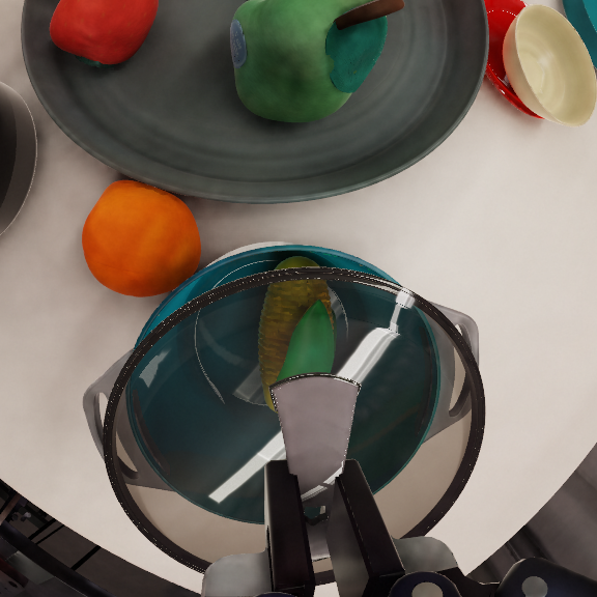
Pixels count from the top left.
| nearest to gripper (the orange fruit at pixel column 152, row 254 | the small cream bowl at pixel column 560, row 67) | the orange fruit |
